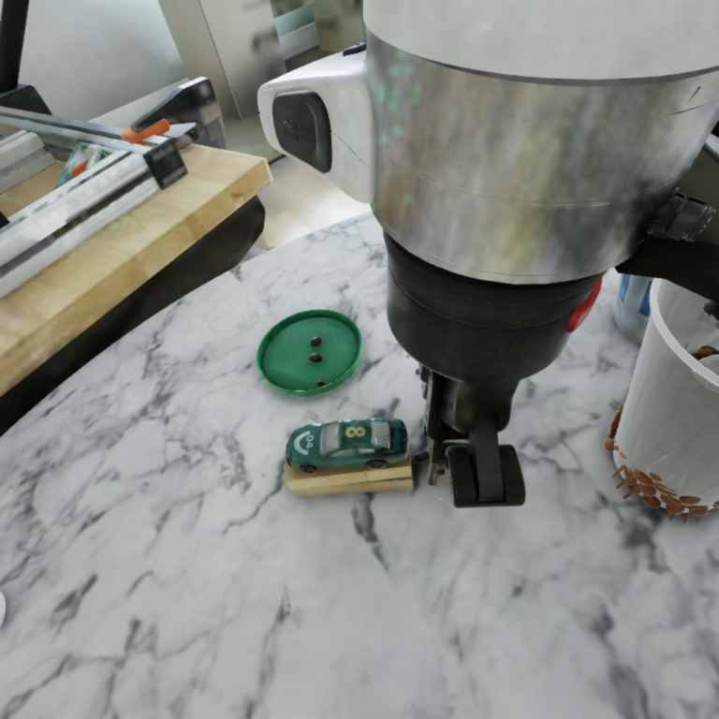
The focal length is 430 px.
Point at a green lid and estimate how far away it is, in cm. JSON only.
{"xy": [295, 364], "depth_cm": 34.5}
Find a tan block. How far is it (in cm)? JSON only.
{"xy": [393, 485], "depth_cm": 26.5}
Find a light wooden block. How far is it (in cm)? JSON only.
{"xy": [323, 476], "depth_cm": 25.3}
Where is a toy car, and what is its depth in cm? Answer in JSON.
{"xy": [370, 445], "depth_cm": 24.1}
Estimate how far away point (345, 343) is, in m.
0.352
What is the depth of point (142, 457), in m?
0.316
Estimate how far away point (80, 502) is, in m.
0.300
